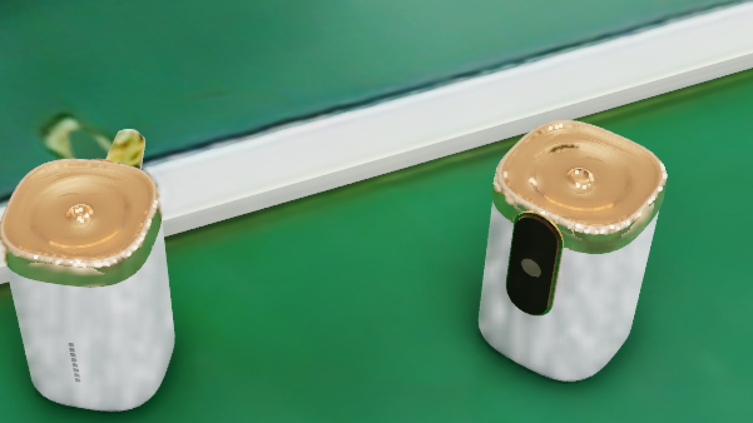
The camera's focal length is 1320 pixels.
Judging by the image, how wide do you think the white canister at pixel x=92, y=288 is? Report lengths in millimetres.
Around 53 millimeters, I'd say.

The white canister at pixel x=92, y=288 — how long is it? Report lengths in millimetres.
87 millimeters.

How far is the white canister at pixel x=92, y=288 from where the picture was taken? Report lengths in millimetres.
About 416 millimeters from the camera.

